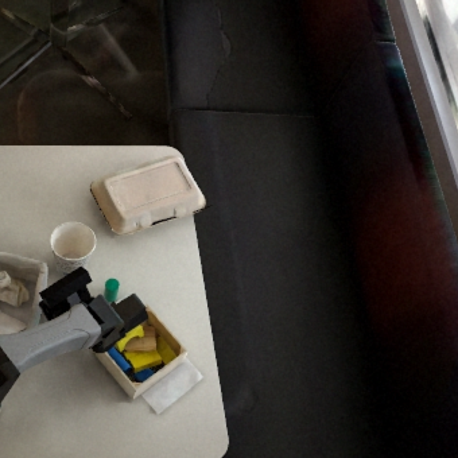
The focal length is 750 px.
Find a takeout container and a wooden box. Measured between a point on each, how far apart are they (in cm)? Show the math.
Takeout container: pixel (127, 202), depth ≈ 163.1 cm
Wooden box: pixel (166, 333), depth ≈ 154.3 cm
Gap across the image ≈ 29.0 cm
Depth gap = 163.1 - 154.3 = 8.8 cm
Total distance = sqrt(gap across the image^2 + depth gap^2) = sqrt(29.0^2 + 8.8^2) = 30.3 cm
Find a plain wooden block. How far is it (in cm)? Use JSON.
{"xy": [139, 344], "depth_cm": 153.2}
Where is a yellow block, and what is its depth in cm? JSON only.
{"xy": [143, 360], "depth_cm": 151.6}
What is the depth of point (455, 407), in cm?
166.4
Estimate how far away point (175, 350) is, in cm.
155.8
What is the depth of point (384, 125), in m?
1.99
